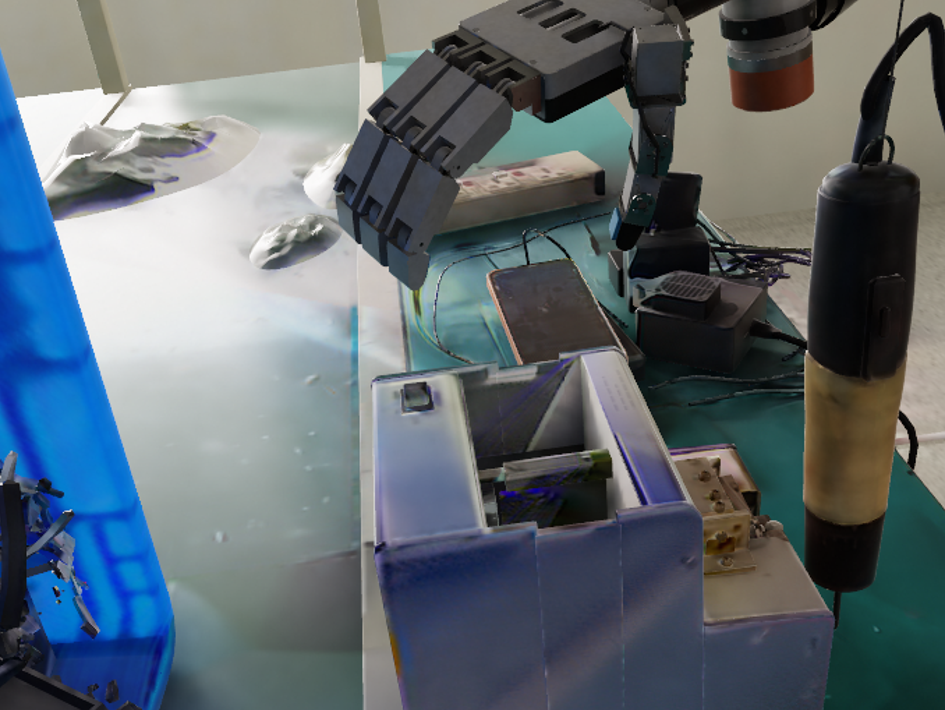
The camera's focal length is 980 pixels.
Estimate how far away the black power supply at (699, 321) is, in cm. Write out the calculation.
Actual span ~ 10.9 cm
Opposite edges: (635, 313), (780, 331)
Apparent span = sqrt((780 - 635)**2 + (331 - 313)**2) = 146 px
Depth = focal length * actual span / apparent span = 980 * 10.9 / 146 = 73.2 cm
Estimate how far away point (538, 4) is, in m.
0.710
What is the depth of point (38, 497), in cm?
40.7
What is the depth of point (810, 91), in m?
0.819
